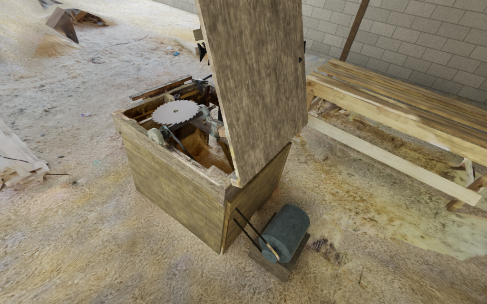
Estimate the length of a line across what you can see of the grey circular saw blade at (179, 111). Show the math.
Physical span ≈ 28.9 cm
Edge pixels: (153, 116), (199, 108)
Span in pixels = √((199 − 153)² + (116 − 108)²) = 47 px
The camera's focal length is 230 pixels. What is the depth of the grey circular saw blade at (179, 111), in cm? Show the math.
Depth = focal length × physical span ÷ span in pixels = 230 × 28.9 ÷ 47 = 141.4 cm
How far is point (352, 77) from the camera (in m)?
2.304
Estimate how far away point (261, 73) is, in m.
1.068
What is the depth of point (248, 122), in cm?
104.4
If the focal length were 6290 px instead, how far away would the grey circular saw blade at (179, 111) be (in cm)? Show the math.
Depth = focal length × physical span ÷ span in pixels = 6290 × 28.9 ÷ 47 = 3867.7 cm
